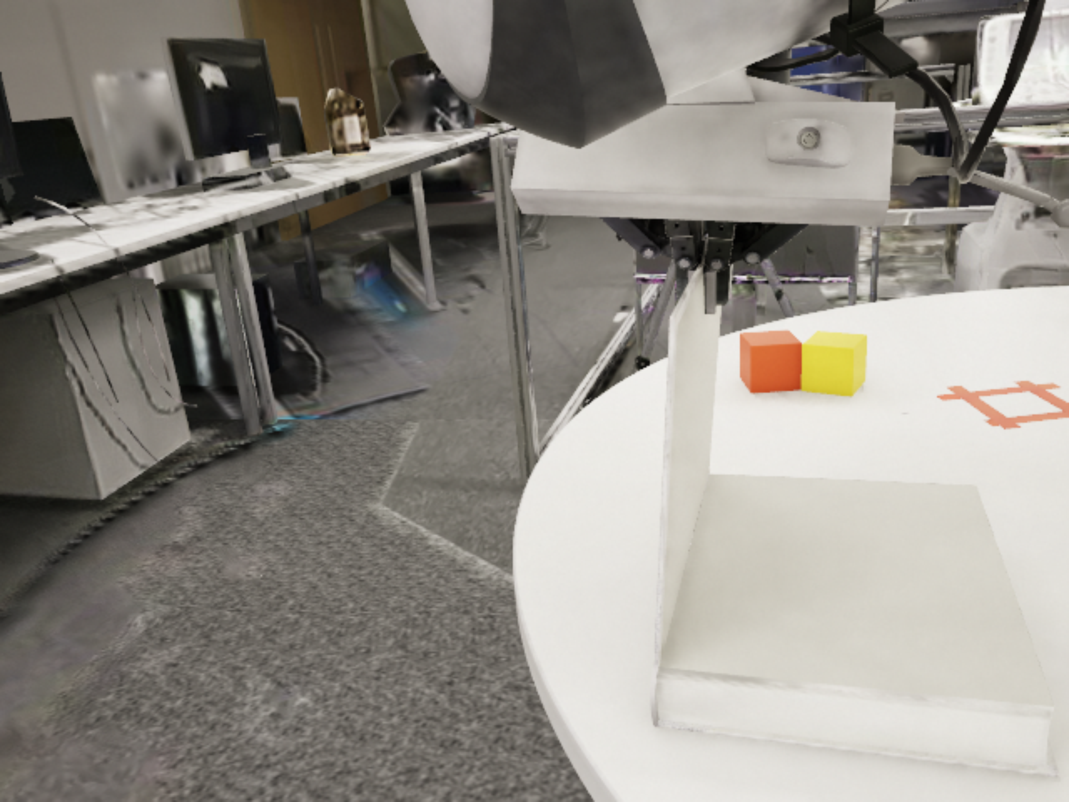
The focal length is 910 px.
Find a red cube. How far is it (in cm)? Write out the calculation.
Pixel: (777, 371)
Edges: (770, 330), (770, 392)
Apparent span = 392 - 330 = 62 px
Actual span ≈ 6.5 cm
Distance from the camera = focal length · actual span / apparent span = 910 · 6.5 / 62 = 95.4 cm
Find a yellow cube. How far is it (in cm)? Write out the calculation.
Pixel: (825, 375)
Edges: (802, 361), (866, 366)
Apparent span = √((866 - 802)² + (366 - 361)²) = 64 px
Actual span ≈ 6.6 cm
Distance from the camera = focal length · actual span / apparent span = 910 · 6.6 / 64 = 93.8 cm
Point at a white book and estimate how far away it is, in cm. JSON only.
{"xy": [916, 644], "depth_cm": 45.7}
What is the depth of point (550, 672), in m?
0.517
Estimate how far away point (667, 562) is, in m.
0.443
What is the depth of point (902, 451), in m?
0.753
